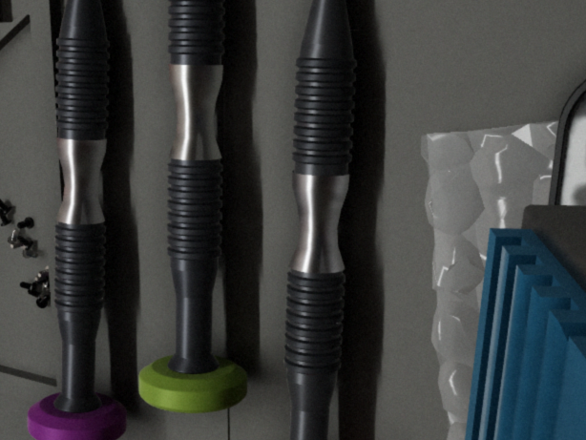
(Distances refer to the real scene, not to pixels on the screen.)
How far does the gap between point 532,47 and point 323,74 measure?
0.101 feet

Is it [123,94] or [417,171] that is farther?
[123,94]

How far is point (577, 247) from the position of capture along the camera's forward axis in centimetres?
7.1

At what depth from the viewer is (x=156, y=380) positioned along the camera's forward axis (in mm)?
171

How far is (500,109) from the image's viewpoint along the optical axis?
152 millimetres

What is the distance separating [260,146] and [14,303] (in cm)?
7.3

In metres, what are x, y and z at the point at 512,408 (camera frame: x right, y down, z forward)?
(0.016, 0.014, 0.072)

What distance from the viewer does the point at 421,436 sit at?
0.170 meters

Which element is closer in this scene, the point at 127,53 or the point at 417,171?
the point at 417,171

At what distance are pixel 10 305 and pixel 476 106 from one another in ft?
0.370

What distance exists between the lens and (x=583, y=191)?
13.8 centimetres

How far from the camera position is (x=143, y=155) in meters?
0.186

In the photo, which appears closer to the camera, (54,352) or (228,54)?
(228,54)

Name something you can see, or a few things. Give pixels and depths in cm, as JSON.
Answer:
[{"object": "purple-capped screwdriver", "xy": [79, 123], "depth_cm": 17.9}, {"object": "green-capped screwdriver", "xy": [198, 22], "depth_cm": 16.2}]

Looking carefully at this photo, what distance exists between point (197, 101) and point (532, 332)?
10.7 centimetres

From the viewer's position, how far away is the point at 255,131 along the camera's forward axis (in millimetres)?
174

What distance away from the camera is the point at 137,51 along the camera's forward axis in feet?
0.597

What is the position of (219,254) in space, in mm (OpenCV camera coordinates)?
(-13, 6, 172)
